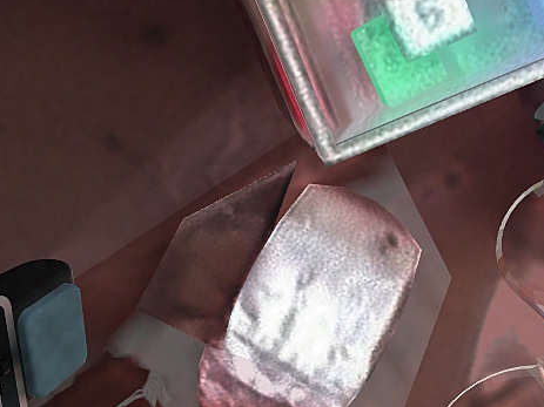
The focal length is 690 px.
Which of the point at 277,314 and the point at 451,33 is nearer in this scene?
the point at 451,33

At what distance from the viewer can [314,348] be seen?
0.39 meters

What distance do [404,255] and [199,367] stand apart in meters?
0.13

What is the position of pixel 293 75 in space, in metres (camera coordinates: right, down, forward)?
(0.007, -0.043, 0.231)

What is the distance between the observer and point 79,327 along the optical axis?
6.35 inches

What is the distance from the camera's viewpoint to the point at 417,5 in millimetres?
230

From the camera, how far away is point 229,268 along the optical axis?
0.37m

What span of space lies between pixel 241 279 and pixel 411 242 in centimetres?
9.4

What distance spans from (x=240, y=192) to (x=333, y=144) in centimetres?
12.9

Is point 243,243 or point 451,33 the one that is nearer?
point 451,33

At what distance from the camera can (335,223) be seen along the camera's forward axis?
369mm

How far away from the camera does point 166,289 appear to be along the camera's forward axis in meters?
0.37

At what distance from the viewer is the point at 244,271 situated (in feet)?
1.23

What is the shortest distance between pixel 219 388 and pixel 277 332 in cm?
4.6

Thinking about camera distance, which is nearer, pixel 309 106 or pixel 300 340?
pixel 309 106

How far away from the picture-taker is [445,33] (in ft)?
0.77

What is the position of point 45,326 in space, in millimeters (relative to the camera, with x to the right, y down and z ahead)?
(-49, 27, 150)

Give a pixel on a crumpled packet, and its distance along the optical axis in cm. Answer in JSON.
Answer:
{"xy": [331, 320], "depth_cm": 38.5}
